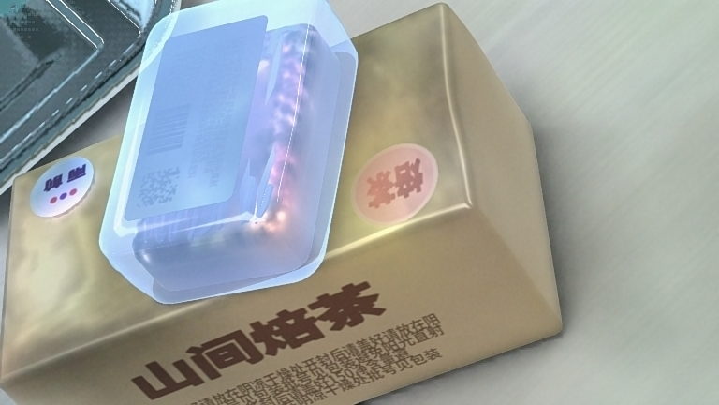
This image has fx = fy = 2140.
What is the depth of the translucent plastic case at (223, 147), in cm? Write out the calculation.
Physical size ≈ 6.5 cm
Opposite edges: (124, 129), (340, 169)
Apparent size = √((340 − 124)² + (169 − 129)²) = 220 px
Depth = focal length × physical size ÷ apparent size = 2140 × 6.5 ÷ 220 = 63.2 cm
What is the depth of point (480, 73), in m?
0.645
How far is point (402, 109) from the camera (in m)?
0.621
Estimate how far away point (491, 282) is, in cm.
61.4
